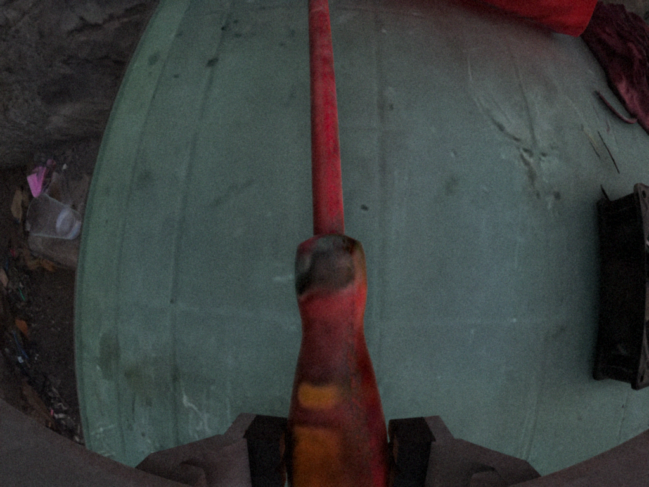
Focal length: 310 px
Prompt: Depth to the clear plastic cup located at column 68, row 222, please. Reply in plain English.
Response: The camera is 54.0 centimetres from the clear plastic cup located at column 68, row 222.

Prompt: Can you tell how far the point at column 462, row 57 is from the camera? Reply in plain English.
Response: The depth is 16.4 centimetres.

Prompt: What's the depth to the point at column 423, row 109? Reply in plain English.
Response: 15.7 centimetres, roughly.

Prompt: Quick one: depth of the point at column 293, row 293? Reply in plain English.
Response: It's roughly 14.1 centimetres from the lens.

